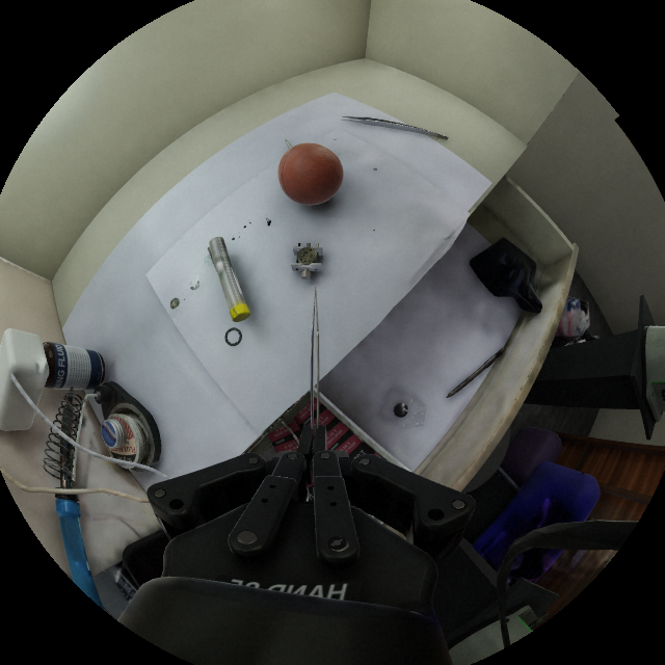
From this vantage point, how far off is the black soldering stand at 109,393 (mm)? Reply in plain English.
I'd estimate 179 millimetres.
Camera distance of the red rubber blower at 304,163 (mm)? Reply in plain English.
171 millimetres from the camera.
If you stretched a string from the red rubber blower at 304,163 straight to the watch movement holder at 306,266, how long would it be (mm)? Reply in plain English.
The distance is about 90 millimetres.
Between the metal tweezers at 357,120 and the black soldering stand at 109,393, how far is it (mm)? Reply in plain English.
~450 millimetres
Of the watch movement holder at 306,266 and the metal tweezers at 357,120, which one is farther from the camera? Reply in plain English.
The metal tweezers, by depth.
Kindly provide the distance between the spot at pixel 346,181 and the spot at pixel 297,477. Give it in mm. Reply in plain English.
About 267 millimetres.
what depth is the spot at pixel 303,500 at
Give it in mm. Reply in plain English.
Maybe 101 millimetres.
